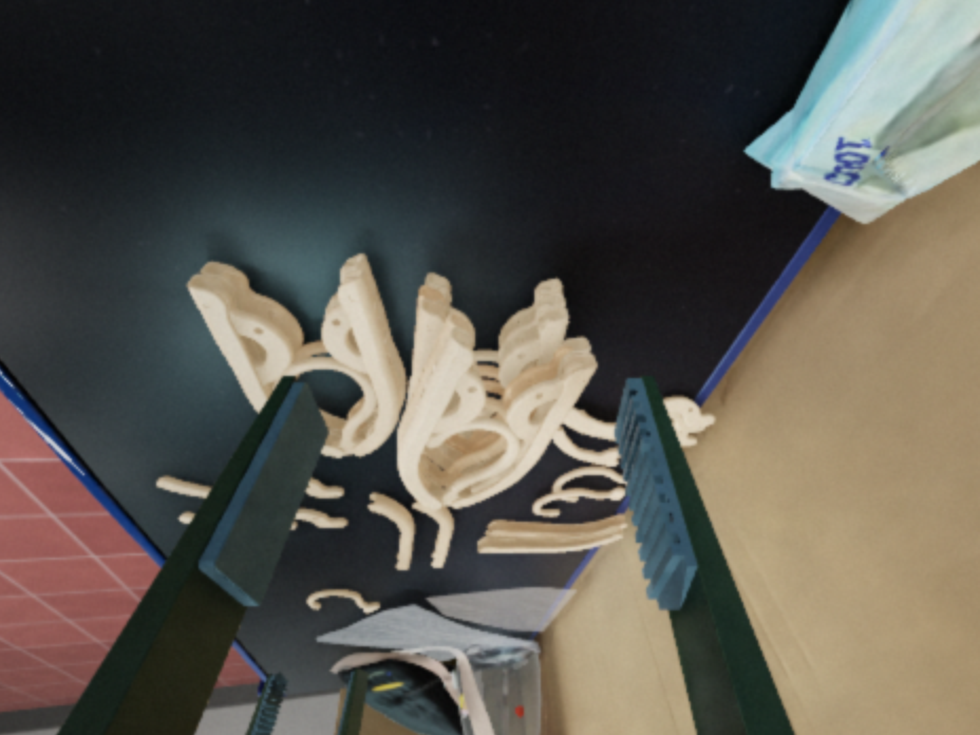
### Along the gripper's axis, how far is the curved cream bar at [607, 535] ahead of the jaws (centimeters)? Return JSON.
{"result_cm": 9.8}

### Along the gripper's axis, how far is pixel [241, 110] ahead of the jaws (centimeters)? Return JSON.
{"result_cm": 8.4}

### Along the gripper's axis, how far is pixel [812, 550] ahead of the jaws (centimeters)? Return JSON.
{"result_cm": 2.2}

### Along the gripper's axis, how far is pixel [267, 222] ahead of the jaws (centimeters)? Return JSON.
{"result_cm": 8.4}

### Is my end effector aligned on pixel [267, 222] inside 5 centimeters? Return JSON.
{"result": false}

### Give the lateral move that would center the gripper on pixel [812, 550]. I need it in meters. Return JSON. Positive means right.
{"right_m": 0.175}

